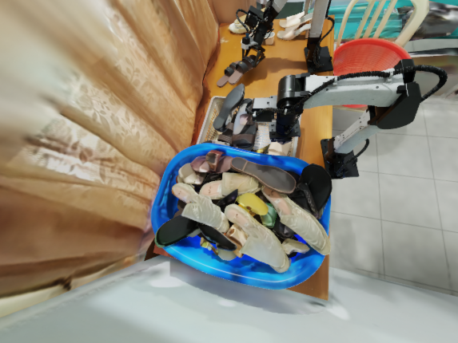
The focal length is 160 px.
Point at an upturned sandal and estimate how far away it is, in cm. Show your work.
Location: (270, 174)
Endpoints: (233, 157), (294, 188)
Span in the image = √((294 - 233)² + (188 - 157)²) = 68 px
Physical span ≈ 24.5 cm
Depth = focal length × physical span / span in the image = 160 × 24.5 / 68 = 57.6 cm
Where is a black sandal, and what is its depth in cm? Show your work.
Location: (308, 199)
Endpoints: (302, 208), (326, 170)
Span in the image = √((326 - 302)² + (208 - 170)²) = 45 px
Physical span ≈ 14.4 cm
Depth = focal length × physical span / span in the image = 160 × 14.4 / 45 = 51.2 cm
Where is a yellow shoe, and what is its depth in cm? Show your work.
Location: (252, 201)
Endpoints: (240, 195), (265, 214)
Span in the image = √((265 - 240)² + (214 - 195)²) = 31 px
Physical span ≈ 10.6 cm
Depth = focal length × physical span / span in the image = 160 × 10.6 / 31 = 54.7 cm
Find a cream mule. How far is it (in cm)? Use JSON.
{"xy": [295, 219], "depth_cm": 44.8}
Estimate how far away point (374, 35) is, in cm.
104.4
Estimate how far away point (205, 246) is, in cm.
53.3
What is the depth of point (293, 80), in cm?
36.8
